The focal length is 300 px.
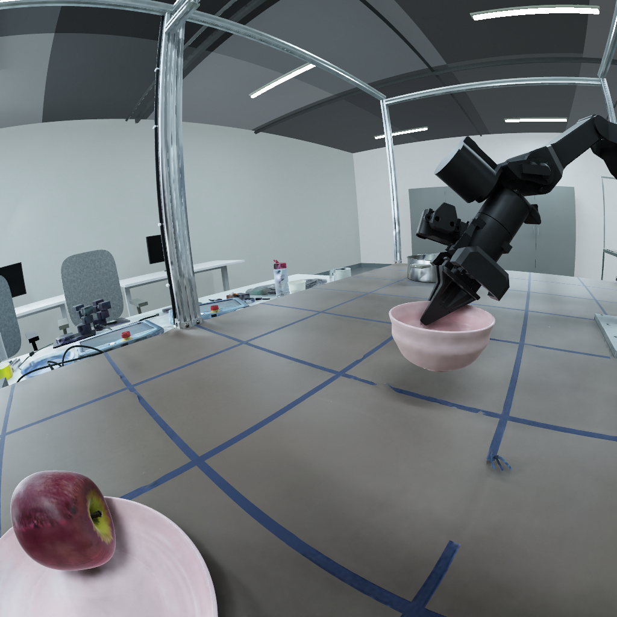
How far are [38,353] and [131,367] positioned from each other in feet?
2.456

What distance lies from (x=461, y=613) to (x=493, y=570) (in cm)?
3.9

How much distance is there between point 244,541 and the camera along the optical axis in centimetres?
17.6

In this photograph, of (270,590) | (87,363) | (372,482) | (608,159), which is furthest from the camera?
(87,363)

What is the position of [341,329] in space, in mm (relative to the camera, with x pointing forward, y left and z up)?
(627, -70, -45)

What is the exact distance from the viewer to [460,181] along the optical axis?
0.981ft

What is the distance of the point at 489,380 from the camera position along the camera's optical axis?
361 mm

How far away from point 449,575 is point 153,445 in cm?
31.2

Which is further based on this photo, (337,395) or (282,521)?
(337,395)

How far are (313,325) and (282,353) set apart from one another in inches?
6.11

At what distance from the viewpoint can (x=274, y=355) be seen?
524mm

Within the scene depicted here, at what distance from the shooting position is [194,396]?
398mm

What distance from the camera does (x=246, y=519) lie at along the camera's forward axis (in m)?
0.198

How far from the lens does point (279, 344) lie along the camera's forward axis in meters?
0.573

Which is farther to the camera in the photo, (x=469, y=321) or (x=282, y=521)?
(x=469, y=321)

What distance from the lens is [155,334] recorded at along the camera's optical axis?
0.871 metres

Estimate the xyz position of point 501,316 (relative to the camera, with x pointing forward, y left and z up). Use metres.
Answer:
(0.608, -0.449, -0.018)
